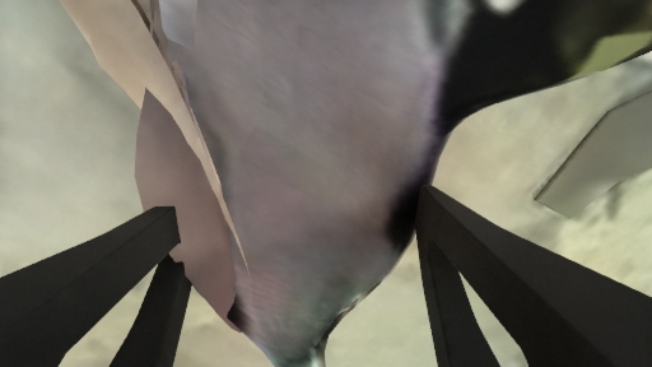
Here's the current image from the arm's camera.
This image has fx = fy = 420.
[request] Which one is farther, camera-wise: the scrap seen at (x=615, y=131) or the spot at pixel (x=80, y=274)?
[reply] The scrap seen at (x=615, y=131).
[request] Which one is farther, camera-wise: the spot at pixel (x=349, y=208) or the spot at pixel (x=616, y=128)?
[reply] The spot at pixel (x=616, y=128).
[request] Which one is farther, camera-wise: the spot at pixel (x=443, y=305) or the spot at pixel (x=350, y=235)?
[reply] The spot at pixel (x=350, y=235).
[request] Along the viewing direction, how far away is the spot at pixel (x=438, y=57) (mm)?
[reply] 96 millimetres.
[request] What's the camera depth reading for the spot at pixel (x=176, y=335) (mm)?
[reply] 103 millimetres.
